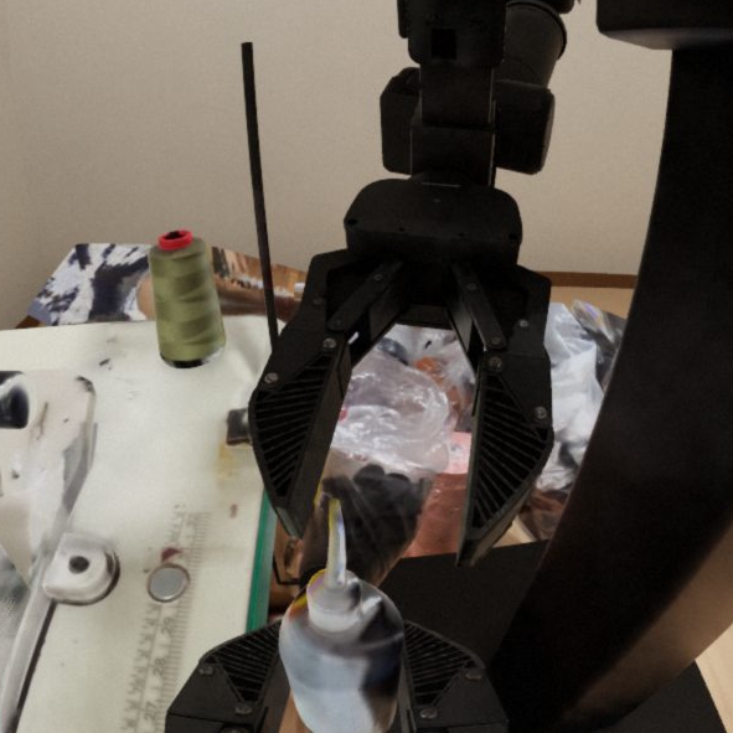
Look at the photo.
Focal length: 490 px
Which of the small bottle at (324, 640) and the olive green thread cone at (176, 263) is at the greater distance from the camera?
The olive green thread cone is the more distant one.
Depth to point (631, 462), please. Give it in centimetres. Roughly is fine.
I'd estimate 29 cm.
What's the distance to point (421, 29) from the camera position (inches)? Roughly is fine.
Looks like 7 in.
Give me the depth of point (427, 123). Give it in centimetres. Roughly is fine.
Maybe 22 cm.
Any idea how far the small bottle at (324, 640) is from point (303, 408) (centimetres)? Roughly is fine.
My estimate is 7 cm.
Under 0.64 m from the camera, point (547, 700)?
Yes.
